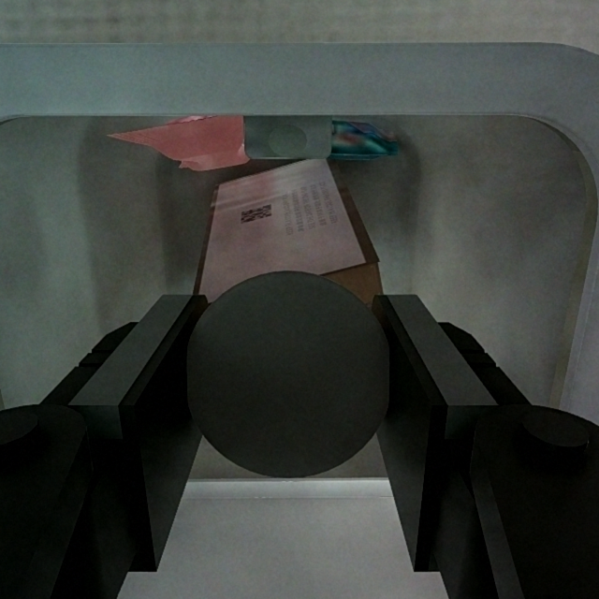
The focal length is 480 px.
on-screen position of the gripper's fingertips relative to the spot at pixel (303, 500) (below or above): Above.
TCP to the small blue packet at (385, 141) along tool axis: 6.5 inches.
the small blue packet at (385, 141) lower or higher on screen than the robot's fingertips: Higher.
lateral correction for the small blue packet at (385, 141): Right.
